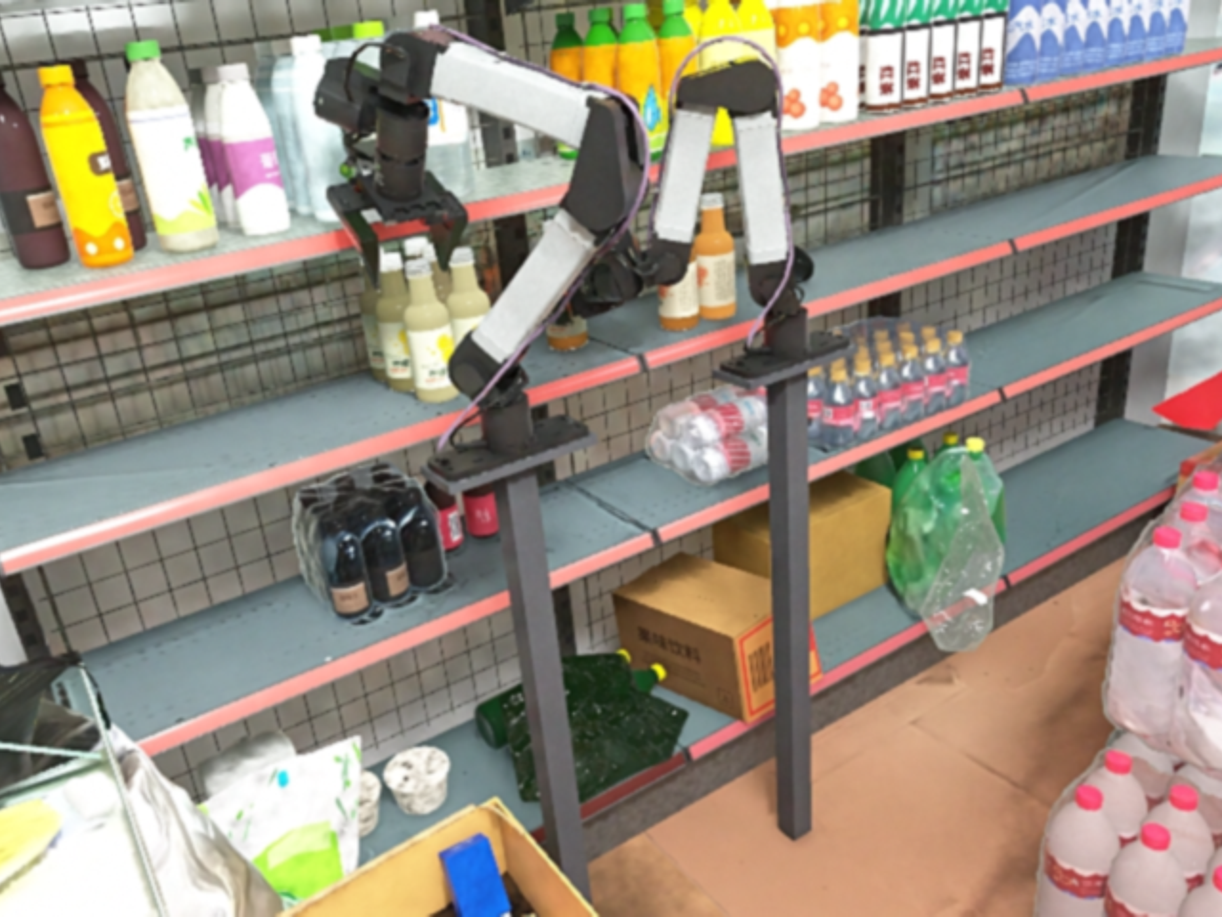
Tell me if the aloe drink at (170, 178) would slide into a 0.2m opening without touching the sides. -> Yes
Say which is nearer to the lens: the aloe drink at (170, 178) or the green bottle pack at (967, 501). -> The aloe drink
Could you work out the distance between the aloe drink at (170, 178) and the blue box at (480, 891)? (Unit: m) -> 0.99m
